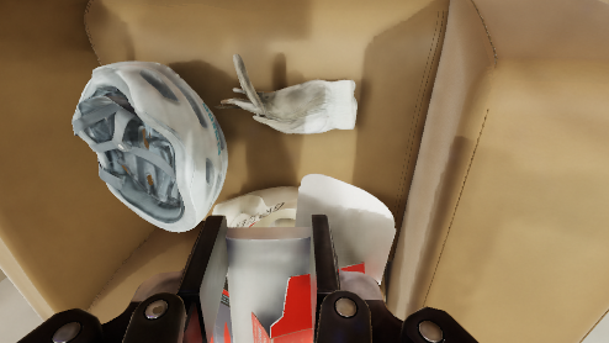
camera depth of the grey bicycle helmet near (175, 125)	37 cm.
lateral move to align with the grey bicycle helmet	Left by 13 cm.
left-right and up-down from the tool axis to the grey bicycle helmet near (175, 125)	Left by 13 cm, down by 4 cm.
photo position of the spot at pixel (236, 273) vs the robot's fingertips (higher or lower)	Lower.
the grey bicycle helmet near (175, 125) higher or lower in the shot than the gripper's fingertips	Higher.
